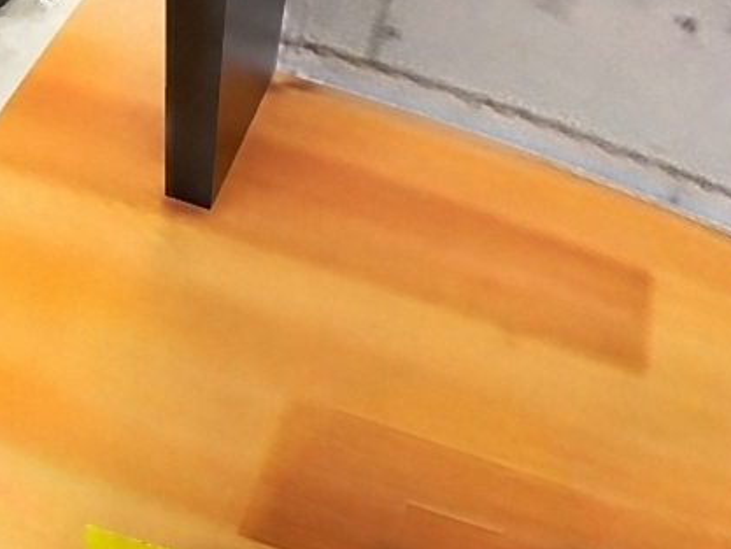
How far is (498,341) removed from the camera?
16.9 cm

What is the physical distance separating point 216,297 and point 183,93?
0.04 meters

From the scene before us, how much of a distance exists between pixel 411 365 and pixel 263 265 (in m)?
0.04

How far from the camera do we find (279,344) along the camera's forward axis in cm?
15.8

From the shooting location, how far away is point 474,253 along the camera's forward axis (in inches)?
7.06

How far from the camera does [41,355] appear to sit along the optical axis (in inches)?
5.75

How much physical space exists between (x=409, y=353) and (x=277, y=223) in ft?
0.13

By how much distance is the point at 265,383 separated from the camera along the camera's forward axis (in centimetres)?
15.3

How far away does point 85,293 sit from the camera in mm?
155

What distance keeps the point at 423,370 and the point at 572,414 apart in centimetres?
3.4

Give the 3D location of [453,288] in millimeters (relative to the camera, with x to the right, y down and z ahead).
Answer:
(19, 3, 173)

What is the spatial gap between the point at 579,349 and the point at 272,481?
0.07 meters

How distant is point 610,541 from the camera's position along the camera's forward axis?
0.15 metres

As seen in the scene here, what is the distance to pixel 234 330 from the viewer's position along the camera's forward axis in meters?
0.16

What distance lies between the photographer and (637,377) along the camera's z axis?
17.1 centimetres

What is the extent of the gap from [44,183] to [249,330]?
58 millimetres

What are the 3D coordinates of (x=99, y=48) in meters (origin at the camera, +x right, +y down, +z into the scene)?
(-0.067, -0.059, 0.191)

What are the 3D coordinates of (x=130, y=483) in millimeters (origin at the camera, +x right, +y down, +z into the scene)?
(-42, 38, 137)
